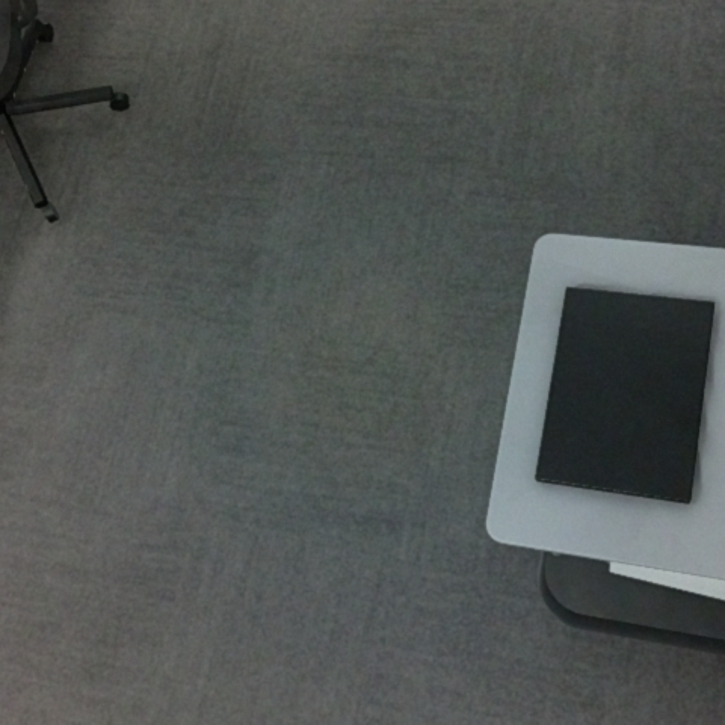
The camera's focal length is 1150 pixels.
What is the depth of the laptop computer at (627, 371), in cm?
183.7
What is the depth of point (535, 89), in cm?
292.6
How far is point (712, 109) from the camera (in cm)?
279.9
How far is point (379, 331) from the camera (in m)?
2.797
